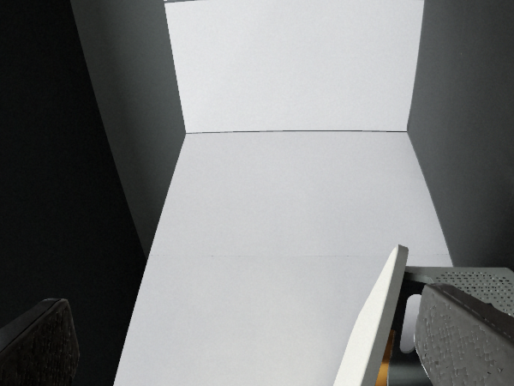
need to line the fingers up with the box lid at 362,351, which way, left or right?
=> right
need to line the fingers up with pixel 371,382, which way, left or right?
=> right
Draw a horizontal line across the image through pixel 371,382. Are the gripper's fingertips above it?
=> yes
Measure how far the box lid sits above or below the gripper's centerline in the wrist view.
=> down 25.7 centimeters
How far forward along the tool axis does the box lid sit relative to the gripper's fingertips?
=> roughly 31.8 centimeters
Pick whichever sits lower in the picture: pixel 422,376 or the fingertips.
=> pixel 422,376
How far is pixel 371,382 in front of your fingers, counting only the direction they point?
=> roughly 24.2 centimeters
